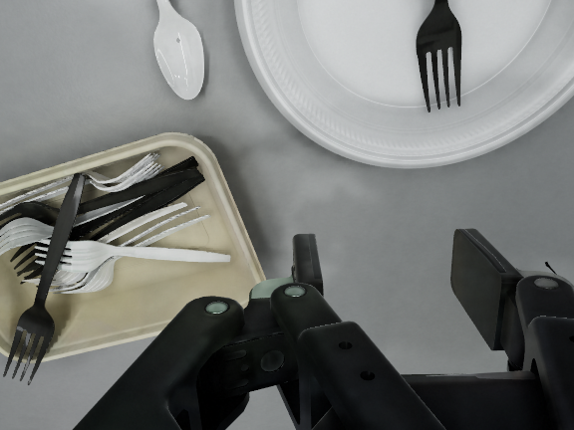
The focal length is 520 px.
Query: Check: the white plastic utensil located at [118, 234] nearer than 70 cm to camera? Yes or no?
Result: yes
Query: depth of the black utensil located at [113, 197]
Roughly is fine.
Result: 36 cm, roughly.
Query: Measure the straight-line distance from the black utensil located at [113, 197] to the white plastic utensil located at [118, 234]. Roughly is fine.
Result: Looks like 3 cm.
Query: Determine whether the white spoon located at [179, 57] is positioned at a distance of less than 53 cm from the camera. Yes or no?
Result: yes
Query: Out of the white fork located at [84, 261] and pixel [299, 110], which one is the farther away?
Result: The white fork located at [84, 261] is the farther one.
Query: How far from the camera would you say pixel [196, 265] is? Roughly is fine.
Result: It's about 41 cm away.
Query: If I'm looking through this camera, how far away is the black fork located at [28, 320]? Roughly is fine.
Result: I'd estimate 39 cm.
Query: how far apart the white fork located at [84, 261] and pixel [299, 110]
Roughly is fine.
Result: roughly 19 cm
